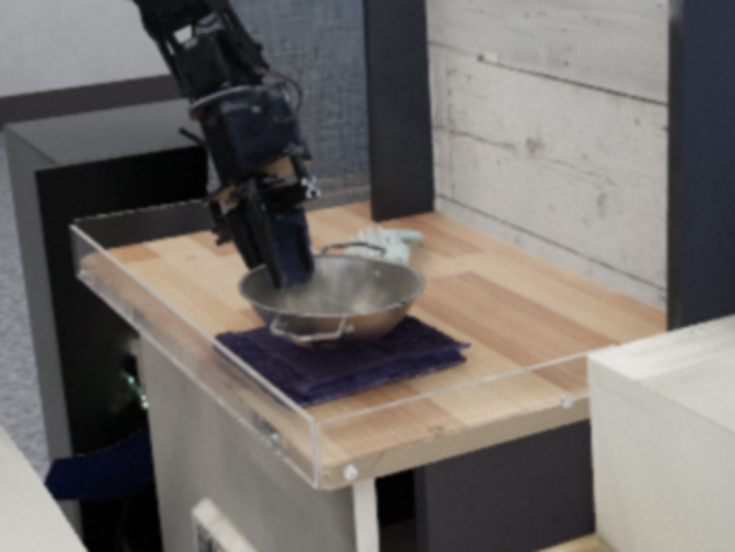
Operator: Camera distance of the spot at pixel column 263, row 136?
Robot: Roughly 775 mm
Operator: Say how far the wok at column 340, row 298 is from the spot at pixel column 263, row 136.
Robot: Roughly 100 mm
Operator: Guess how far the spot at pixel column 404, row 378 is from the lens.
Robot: Roughly 721 mm
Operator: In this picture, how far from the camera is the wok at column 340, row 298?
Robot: Roughly 784 mm
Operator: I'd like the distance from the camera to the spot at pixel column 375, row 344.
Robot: Roughly 752 mm
